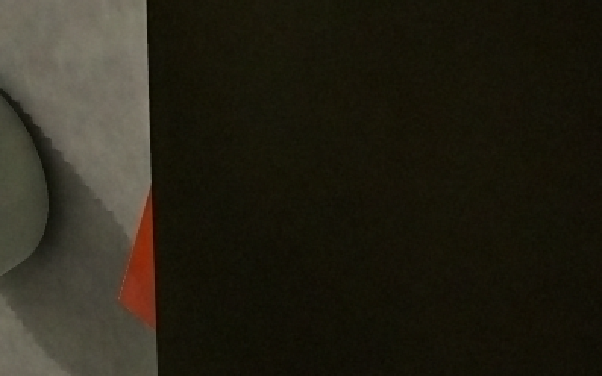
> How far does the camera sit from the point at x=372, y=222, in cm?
18.2cm
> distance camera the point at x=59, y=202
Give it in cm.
37.4cm
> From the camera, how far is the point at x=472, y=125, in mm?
163mm
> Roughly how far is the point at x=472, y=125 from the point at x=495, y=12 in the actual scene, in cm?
1.8cm
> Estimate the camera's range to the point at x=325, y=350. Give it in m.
0.201m
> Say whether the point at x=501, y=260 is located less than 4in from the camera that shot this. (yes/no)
No
